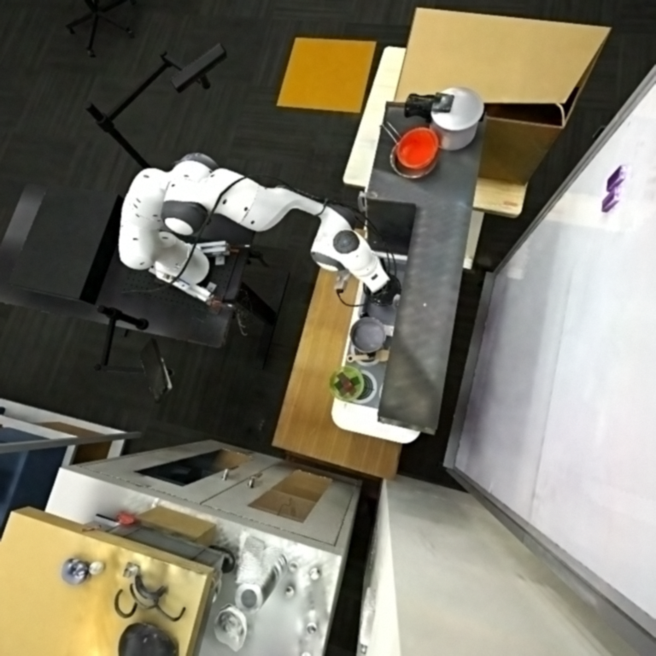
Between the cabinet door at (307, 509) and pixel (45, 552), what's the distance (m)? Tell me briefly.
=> 0.76 meters or so.
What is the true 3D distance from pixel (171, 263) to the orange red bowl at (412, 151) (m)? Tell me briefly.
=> My estimate is 0.88 meters.
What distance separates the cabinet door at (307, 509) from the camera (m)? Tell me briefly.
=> Estimated at 1.32 meters.
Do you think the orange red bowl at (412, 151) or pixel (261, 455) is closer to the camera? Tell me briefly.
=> I'd say the orange red bowl at (412, 151).
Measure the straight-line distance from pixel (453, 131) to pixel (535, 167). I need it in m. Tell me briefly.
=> It comes to 0.68 meters.
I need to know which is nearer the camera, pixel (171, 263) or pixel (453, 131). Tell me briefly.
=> Pixel (453, 131) sits closer.
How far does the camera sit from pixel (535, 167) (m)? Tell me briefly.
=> 1.43 meters, roughly.
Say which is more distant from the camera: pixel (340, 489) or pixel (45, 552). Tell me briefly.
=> I think pixel (340, 489).
